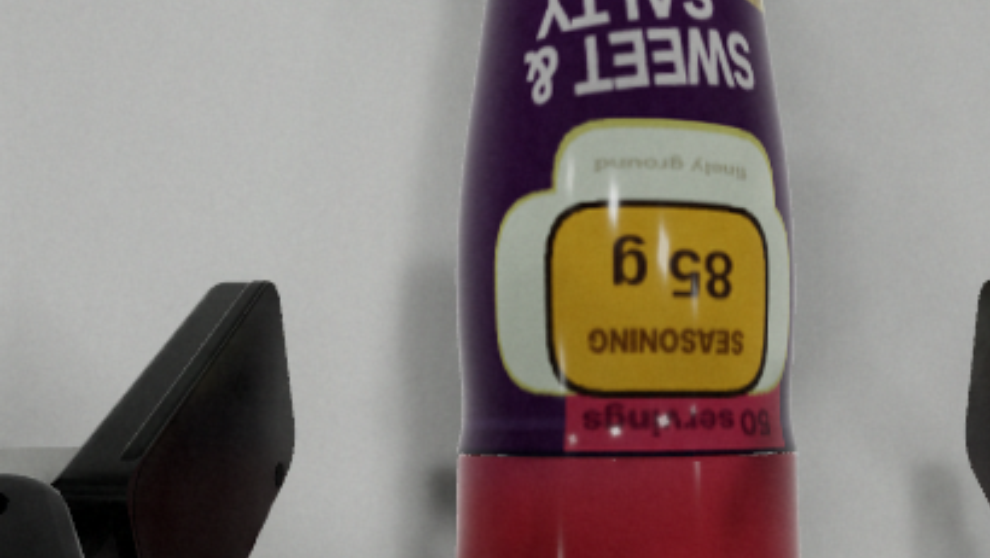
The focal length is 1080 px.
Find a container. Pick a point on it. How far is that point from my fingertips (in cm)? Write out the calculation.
Where the fingertips would meet: at (627, 328), depth: about 12.5 cm
Container: at (609, 250), depth: about 13.8 cm
Forward = object depth - fingertip depth = 13.8 - 12.5 = 1.3 cm
Right of the fingertips: about -0.2 cm
Down from the fingertips: about -0.9 cm
Straight-line distance = sqrt(forward^2 + right^2 + down^2) = sqrt(1.3^2 + (-0.2)^2 + (-0.9)^2) = 1.6 cm
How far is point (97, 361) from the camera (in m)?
0.19
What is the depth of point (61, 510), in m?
0.07
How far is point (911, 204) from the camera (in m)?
0.19
